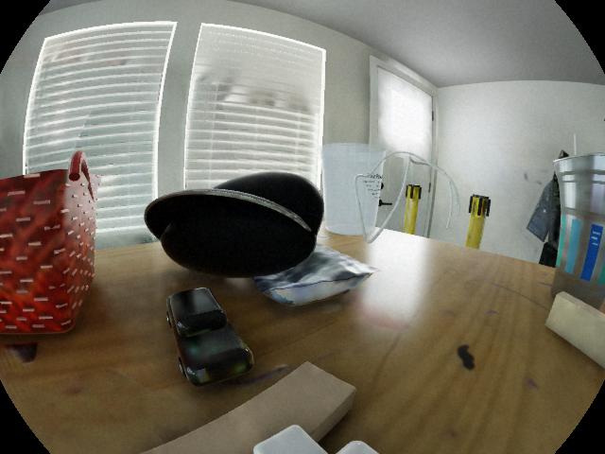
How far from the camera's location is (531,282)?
156 millimetres

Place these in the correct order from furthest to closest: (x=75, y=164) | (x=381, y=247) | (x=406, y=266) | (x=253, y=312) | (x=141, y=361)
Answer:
(x=381, y=247) > (x=406, y=266) > (x=253, y=312) > (x=141, y=361) > (x=75, y=164)

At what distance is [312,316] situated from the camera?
0.467 feet

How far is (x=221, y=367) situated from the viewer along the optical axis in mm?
78

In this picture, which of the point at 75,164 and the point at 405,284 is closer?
the point at 75,164

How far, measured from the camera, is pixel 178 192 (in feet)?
0.48

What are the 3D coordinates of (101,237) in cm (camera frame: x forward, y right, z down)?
(80.2, -93.2, 5.0)

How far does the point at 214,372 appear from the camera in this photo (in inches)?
3.00

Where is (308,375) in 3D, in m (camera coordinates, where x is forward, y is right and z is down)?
(0.076, 0.002, 0.056)

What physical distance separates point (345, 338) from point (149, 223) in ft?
0.63

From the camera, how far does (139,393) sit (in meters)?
0.07

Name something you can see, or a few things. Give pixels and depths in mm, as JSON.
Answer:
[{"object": "black toy car", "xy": [212, 331], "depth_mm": 97}, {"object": "foil packet", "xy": [336, 269], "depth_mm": 157}, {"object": "small wooden block", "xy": [548, 323], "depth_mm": 87}]

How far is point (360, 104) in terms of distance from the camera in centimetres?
155.0

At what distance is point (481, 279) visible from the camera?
18.0cm

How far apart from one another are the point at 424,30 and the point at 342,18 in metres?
0.59

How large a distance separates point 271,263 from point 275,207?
1.74 inches

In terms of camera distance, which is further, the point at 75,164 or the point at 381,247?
the point at 381,247

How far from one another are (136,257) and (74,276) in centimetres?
14.3
